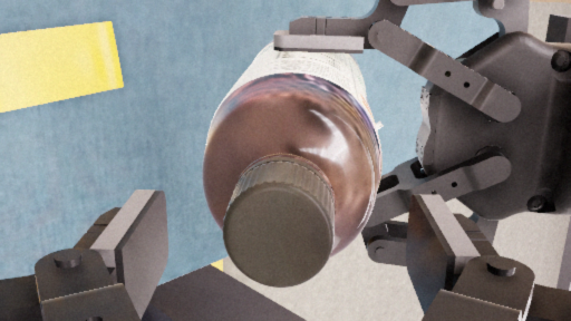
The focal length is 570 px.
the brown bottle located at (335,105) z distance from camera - 17.6 cm
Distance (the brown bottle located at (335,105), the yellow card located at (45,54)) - 24.3 cm
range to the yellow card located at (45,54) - 35.0 cm
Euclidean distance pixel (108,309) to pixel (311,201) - 6.7 cm
